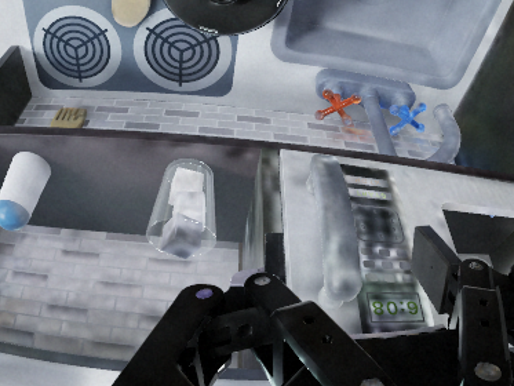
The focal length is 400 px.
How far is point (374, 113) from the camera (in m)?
0.427
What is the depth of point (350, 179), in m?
0.271
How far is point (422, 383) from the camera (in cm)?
7.7
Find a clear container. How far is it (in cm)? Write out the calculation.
Location: (197, 204)
Opposite edges: (152, 207), (214, 207)
Span in pixels = 214 - 152 = 62 px
Physical span ~ 4.2 cm
Distance = focal length * physical span / span in pixels = 400 * 4.2 / 62 = 27.1 cm
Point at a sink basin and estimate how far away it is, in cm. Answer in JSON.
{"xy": [425, 6], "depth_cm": 44.7}
